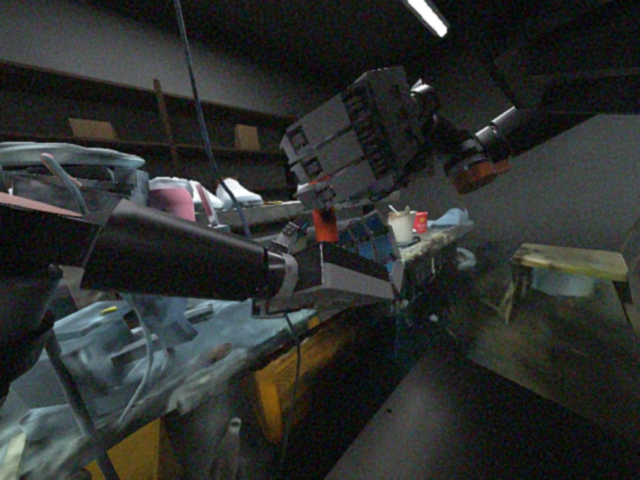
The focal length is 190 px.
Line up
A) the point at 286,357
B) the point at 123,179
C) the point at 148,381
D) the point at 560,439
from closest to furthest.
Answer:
the point at 148,381 → the point at 123,179 → the point at 560,439 → the point at 286,357

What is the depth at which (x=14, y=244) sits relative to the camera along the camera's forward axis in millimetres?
64

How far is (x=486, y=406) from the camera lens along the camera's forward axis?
0.380m

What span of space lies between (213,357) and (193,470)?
27.94 inches

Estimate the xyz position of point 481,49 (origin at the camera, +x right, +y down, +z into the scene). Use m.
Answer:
(0.119, -0.141, 0.137)

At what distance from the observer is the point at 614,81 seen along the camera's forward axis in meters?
0.159

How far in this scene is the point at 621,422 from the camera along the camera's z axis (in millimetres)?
613

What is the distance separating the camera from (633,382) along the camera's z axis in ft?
2.373

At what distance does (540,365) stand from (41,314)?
141.9cm

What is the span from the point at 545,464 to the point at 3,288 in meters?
0.625

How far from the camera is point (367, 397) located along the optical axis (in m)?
0.756

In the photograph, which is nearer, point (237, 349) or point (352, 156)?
point (352, 156)

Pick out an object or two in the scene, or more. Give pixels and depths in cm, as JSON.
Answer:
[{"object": "pale yellow strip", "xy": [20, 441], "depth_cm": 18.2}, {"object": "large beige container", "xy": [401, 220], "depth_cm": 66.3}, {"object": "chair", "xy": [577, 260], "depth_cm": 93.0}, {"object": "blue-grey shoe", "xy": [454, 218], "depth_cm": 92.5}]

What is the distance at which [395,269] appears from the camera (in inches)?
9.84

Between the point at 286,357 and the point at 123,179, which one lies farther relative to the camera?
the point at 286,357

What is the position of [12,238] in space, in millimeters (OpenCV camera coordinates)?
(-105, -1, 64)

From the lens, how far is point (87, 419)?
0.623ft

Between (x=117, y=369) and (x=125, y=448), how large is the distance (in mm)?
612
